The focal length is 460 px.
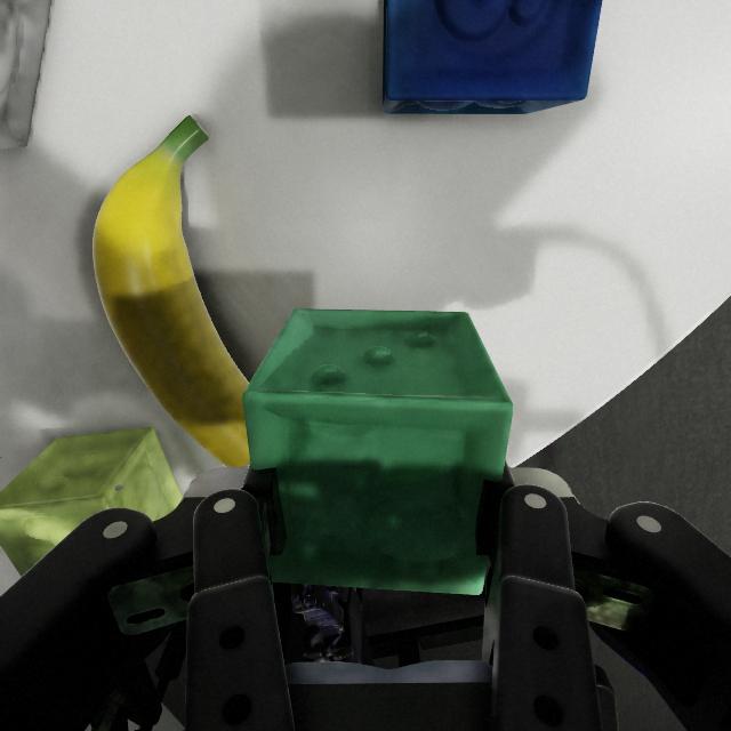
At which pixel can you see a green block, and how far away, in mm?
[335, 399], 91 mm

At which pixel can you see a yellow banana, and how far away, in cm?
(169, 308), 17.7 cm

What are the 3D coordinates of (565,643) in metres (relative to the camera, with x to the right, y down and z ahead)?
(0.026, 0.036, 0.060)

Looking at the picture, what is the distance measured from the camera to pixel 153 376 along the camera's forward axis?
185 mm

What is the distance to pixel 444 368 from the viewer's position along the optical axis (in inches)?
4.39

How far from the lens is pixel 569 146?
0.18 m

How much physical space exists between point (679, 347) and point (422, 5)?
3.801ft

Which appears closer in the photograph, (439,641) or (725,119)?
(725,119)

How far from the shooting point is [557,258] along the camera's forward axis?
19.9cm

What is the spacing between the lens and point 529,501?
87 mm

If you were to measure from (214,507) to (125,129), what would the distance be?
0.525 ft

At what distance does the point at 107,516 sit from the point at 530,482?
0.09 m

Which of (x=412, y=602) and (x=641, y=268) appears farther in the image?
(x=412, y=602)

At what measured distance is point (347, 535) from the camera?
0.11 m

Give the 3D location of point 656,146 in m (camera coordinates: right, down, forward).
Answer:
(0.113, -0.085, 0.180)

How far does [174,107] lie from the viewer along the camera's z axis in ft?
0.57

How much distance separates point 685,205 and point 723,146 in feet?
0.08

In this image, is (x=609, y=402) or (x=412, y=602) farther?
(x=412, y=602)

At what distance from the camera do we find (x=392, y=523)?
10.6 cm
